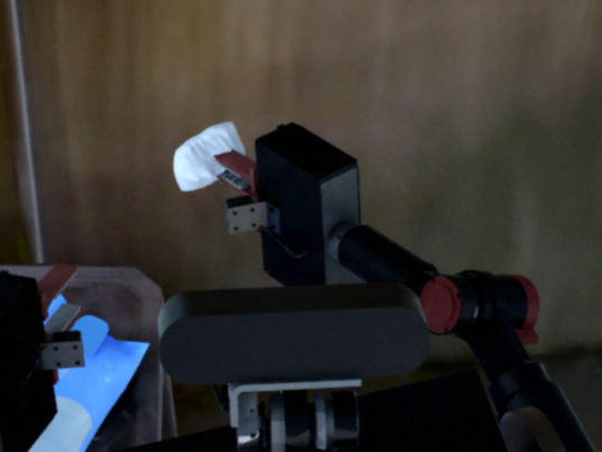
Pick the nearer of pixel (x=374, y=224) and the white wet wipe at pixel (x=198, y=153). white wet wipe at pixel (x=198, y=153)
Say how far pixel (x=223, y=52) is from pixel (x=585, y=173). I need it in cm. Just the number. 46
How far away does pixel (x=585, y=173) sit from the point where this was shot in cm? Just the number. 282
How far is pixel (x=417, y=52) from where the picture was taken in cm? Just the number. 262
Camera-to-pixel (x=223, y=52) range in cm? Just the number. 259
